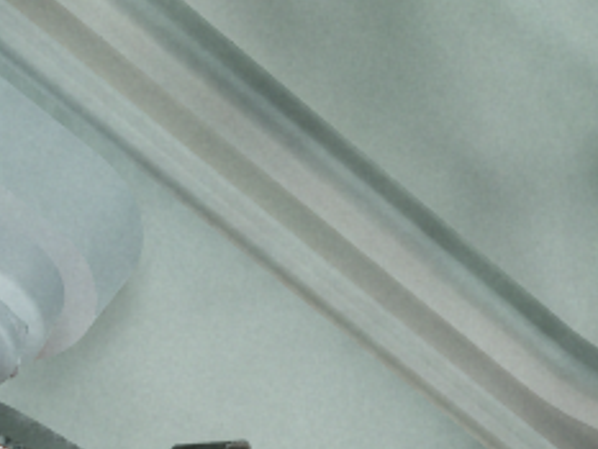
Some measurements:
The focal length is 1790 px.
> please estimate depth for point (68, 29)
The scene depth at point (68, 29) is 36.5 centimetres.
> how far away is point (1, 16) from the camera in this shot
Seen from the camera, point (1, 16) lies at a depth of 36.6 centimetres.
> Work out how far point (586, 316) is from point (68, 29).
The straight-line distance between point (586, 316) and point (68, 29) is 13.5 centimetres.
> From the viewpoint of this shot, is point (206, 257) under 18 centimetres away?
no
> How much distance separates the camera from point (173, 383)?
By my estimate, point (173, 383) is 42.6 centimetres from the camera.
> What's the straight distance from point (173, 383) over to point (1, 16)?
Going straight from point (173, 383) to point (1, 16) covers 10.5 centimetres.
